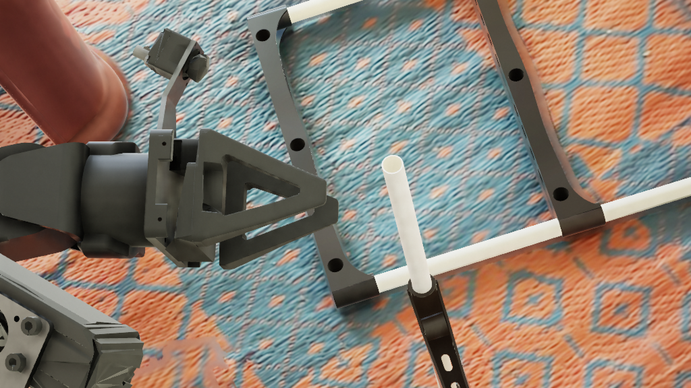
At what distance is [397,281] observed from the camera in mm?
1636

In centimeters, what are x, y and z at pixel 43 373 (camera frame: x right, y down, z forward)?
(-11.1, 6.6, 75.7)

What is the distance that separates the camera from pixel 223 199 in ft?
3.933

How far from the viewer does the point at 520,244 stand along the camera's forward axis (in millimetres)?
1638

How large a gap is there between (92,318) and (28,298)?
25 mm

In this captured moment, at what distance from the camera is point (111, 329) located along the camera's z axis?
2.515ft

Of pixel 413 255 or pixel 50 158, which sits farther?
pixel 413 255

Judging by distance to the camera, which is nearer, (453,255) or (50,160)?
(50,160)

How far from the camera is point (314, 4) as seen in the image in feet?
5.848

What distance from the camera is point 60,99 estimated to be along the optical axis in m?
1.693

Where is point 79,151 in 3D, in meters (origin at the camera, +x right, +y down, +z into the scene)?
(-0.158, -0.025, 1.219)

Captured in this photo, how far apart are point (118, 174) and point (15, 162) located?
61 mm

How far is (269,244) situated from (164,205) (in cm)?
9.2

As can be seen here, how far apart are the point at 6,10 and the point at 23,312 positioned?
2.837ft

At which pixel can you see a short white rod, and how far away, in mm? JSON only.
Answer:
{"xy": [391, 164], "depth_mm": 1265}

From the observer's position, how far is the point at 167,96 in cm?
124.1

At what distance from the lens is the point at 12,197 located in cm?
121.3
